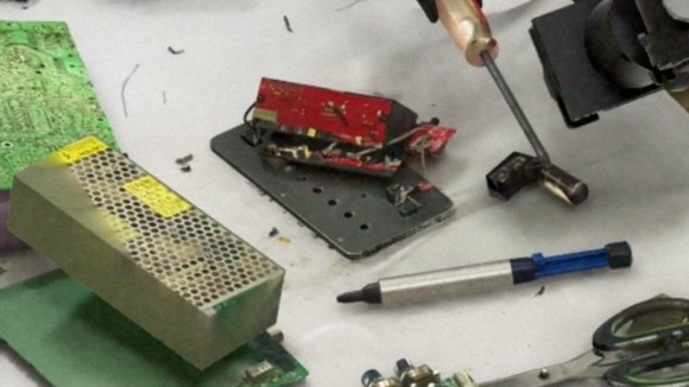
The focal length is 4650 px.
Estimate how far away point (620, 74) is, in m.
2.73
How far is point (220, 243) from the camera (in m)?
2.86
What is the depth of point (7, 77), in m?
3.08
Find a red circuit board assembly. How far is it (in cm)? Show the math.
Pixel: (346, 127)
Edges: (332, 168), (346, 91)
Size in pixels = √((346 - 332)² + (168 - 91)²) = 78 px
Physical size ≈ 5.1 cm
Distance = focal length × physical size / size in pixels = 4650 × 5.1 / 78 = 304.0 cm
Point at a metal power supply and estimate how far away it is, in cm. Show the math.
Pixel: (83, 192)
Edges: (29, 165), (261, 333)
Size in pixels = √((261 - 29)² + (333 - 165)²) = 286 px
Physical size ≈ 18.4 cm
Distance = focal length × physical size / size in pixels = 4650 × 18.4 / 286 = 299.2 cm
